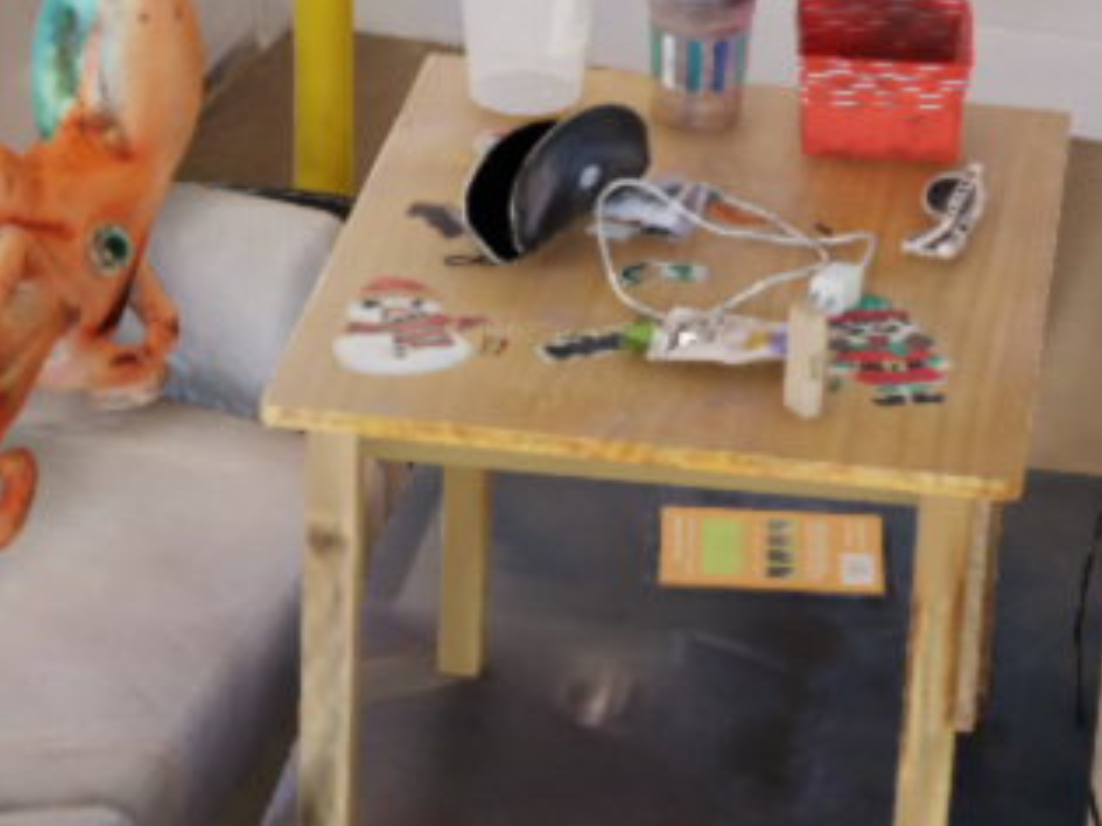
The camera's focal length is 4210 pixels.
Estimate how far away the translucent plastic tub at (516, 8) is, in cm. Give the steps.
Real span ≈ 9.7 cm
Edge pixels: (462, 5), (590, 5)
Span in pixels = 590 − 462 = 128 px
Depth = focal length × real span / span in pixels = 4210 × 9.7 / 128 = 319.0 cm
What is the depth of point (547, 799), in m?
3.353
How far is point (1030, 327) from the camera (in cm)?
292.8
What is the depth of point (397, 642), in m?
3.559
